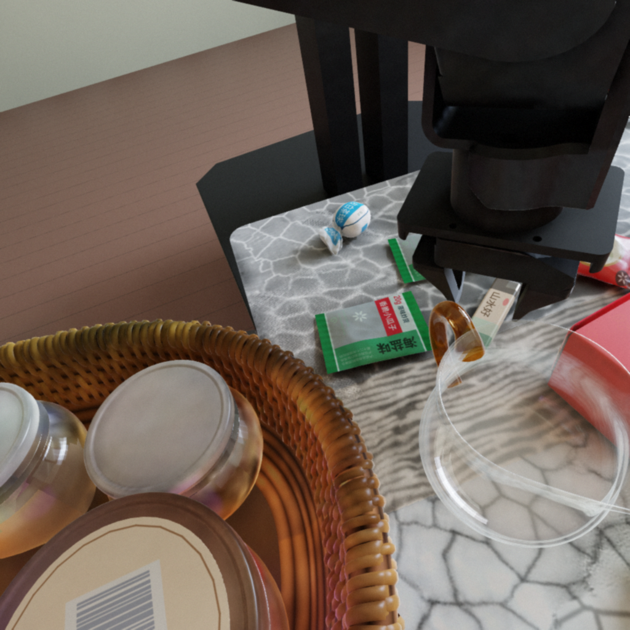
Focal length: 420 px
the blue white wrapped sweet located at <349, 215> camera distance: 40.2 cm
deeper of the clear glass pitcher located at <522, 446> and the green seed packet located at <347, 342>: the green seed packet
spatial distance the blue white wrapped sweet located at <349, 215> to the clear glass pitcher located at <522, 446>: 25.0 cm
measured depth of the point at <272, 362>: 23.3 cm
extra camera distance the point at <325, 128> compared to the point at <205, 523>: 52.9 cm
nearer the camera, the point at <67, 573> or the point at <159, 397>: the point at <67, 573>
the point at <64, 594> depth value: 14.6 cm
